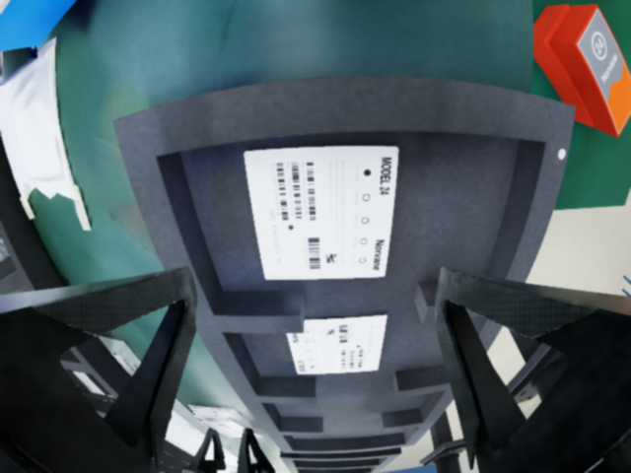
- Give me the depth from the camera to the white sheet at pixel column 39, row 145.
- 11.6 centimeters
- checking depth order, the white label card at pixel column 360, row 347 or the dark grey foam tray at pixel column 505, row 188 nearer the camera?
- the dark grey foam tray
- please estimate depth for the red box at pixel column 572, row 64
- 18.1 centimeters
